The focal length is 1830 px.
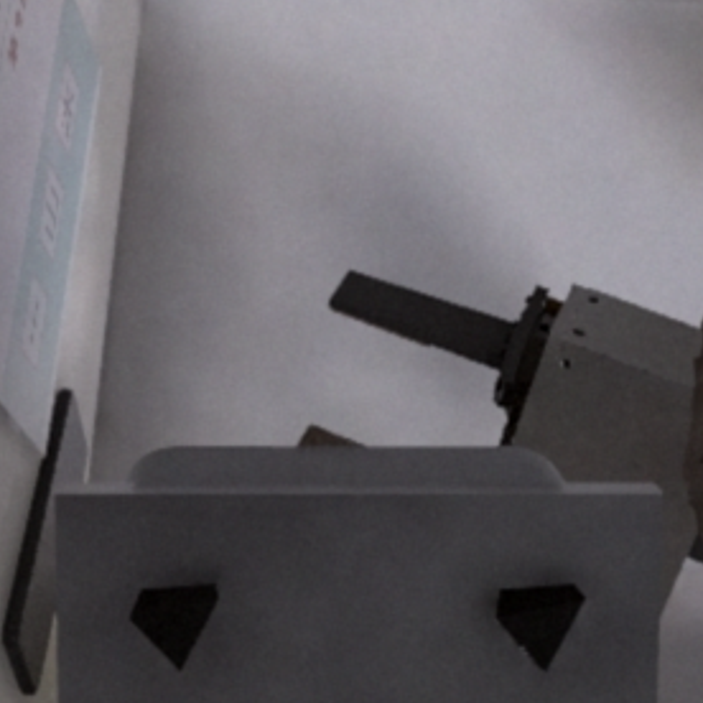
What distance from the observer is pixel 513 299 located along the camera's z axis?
3.432 ft

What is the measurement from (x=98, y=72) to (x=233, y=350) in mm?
186

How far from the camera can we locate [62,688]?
83mm

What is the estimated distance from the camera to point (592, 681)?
0.274 ft

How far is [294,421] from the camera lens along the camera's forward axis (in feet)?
3.413

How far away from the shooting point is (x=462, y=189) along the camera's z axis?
3.473 feet

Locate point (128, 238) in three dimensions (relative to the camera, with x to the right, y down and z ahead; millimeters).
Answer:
(-130, -66, 1064)

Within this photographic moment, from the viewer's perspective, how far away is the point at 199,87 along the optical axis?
3.534ft

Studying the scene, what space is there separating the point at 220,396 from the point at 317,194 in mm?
130

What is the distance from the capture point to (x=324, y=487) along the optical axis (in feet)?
0.271

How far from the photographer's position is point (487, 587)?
8.3 centimetres

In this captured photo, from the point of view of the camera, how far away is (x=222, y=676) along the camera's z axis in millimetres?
83

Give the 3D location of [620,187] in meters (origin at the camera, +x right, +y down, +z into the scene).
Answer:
(0.153, -0.094, 1.054)

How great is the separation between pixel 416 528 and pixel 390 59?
100.8 cm

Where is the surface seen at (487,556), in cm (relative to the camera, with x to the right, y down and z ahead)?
(0.6, 0.9, 8.2)
